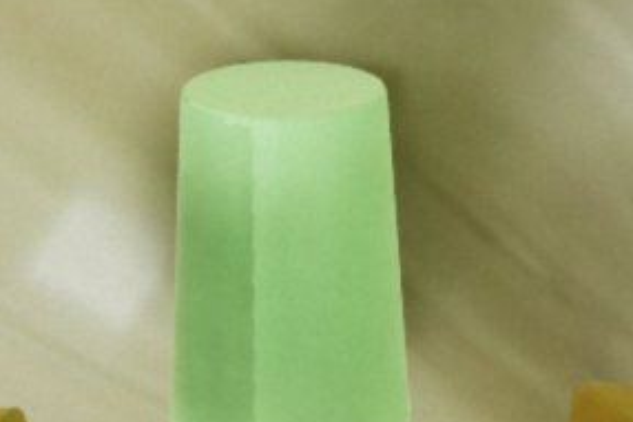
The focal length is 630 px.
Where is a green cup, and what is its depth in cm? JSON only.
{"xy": [317, 281], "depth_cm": 12.0}
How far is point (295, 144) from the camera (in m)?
0.112
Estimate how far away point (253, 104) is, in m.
0.118
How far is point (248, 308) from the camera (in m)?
0.122
